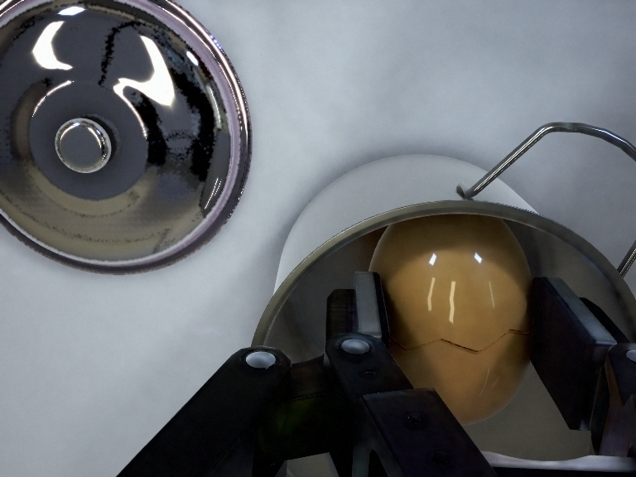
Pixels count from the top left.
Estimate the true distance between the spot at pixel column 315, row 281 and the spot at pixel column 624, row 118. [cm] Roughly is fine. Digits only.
11
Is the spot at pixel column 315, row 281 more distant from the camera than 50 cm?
no
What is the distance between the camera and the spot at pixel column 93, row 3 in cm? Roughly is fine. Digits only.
18
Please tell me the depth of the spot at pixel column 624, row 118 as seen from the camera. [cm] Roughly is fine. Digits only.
20
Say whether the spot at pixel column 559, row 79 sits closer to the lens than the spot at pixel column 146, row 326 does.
yes
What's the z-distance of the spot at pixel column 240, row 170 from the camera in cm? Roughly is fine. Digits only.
20
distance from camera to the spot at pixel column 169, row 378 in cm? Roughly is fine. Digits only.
23
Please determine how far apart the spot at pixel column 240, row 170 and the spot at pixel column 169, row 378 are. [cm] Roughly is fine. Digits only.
8
